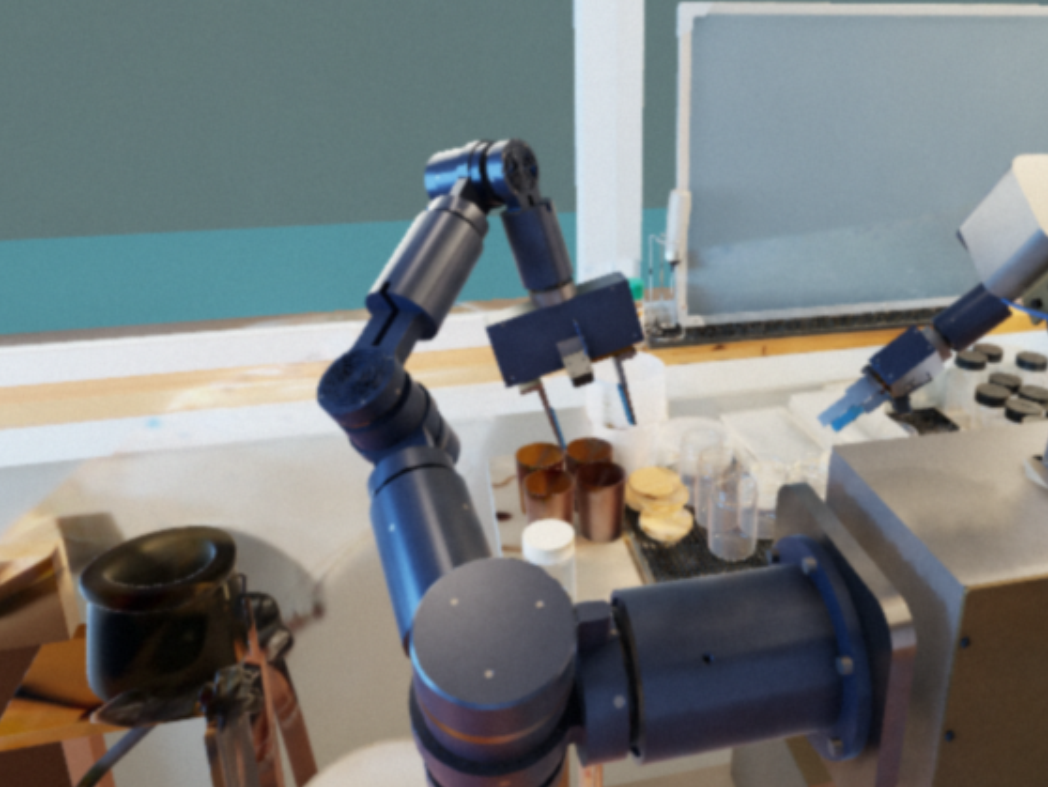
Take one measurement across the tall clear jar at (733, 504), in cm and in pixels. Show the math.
Real size ≈ 11.1 cm
Endpoints: (730, 559), (735, 471)
Size in pixels = √((735 - 730)² + (559 - 471)²) = 88 px
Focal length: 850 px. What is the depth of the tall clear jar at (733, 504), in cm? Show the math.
Distance from the camera = focal length × real size / size in pixels = 850 × 11.1 / 88 = 107.2 cm
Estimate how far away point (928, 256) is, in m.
1.509
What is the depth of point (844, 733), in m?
0.519
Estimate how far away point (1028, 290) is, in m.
0.561
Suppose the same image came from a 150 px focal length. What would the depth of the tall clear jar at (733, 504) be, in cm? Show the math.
Distance from the camera = focal length × real size / size in pixels = 150 × 11.1 / 88 = 18.9 cm
